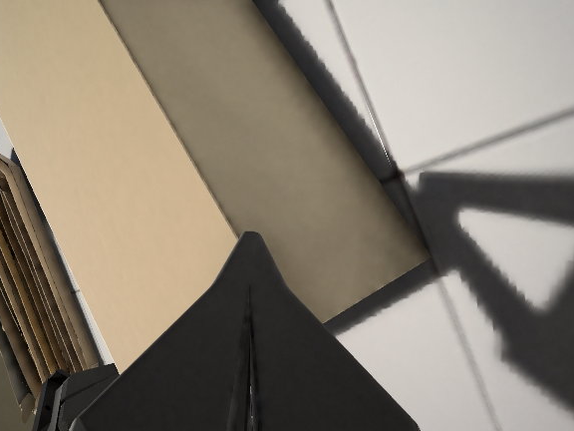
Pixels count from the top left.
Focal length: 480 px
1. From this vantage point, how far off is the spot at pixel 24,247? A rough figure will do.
~65 centimetres.
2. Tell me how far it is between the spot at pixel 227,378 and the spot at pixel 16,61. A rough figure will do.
~23 centimetres.
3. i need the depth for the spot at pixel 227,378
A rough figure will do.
~7 centimetres.
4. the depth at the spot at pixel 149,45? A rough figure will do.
~15 centimetres.
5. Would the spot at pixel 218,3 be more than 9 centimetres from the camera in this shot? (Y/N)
Y.
